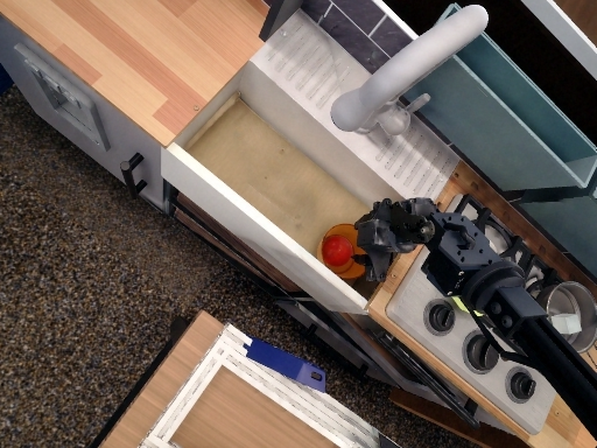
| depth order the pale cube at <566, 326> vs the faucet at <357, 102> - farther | the pale cube |
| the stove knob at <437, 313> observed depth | 53.1 centimeters |
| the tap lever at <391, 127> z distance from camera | 52.4 centimeters |
